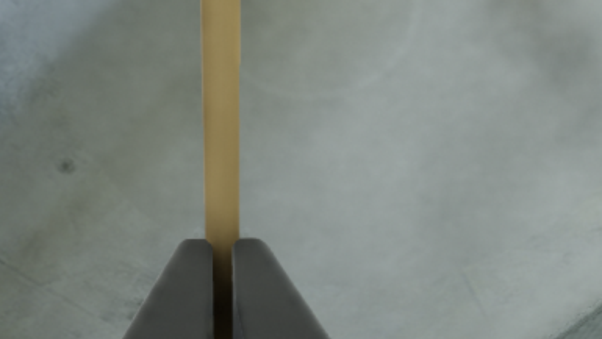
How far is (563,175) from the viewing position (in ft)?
0.675

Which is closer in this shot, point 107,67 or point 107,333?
point 107,67

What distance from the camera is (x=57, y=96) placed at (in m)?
0.191

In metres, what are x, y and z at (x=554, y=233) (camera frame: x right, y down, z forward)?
(0.047, 0.012, 0.213)

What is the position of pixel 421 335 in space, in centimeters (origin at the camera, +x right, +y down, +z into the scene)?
(2.4, 3.3, 22.7)

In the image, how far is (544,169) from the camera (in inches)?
8.06

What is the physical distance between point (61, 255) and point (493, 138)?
0.271 ft

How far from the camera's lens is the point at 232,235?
0.354 feet

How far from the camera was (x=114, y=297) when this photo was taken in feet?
0.715

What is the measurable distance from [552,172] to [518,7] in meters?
0.035

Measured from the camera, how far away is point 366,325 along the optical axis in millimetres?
225

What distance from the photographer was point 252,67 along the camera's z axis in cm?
19.0

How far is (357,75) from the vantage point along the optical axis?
19.2 cm

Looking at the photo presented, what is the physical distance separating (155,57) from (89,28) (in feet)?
0.039

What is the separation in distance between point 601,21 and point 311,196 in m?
0.059

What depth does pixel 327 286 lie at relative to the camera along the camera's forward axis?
0.219m

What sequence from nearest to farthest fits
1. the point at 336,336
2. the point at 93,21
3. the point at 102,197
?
1. the point at 93,21
2. the point at 102,197
3. the point at 336,336

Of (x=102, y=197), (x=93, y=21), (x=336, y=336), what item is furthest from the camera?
(x=336, y=336)

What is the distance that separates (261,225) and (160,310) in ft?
0.386

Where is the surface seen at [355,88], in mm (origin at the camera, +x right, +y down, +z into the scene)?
(9, -14, 193)

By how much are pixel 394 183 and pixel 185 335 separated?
122mm

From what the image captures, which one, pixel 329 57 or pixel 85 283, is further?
pixel 85 283

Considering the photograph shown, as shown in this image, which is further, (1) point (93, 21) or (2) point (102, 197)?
(2) point (102, 197)
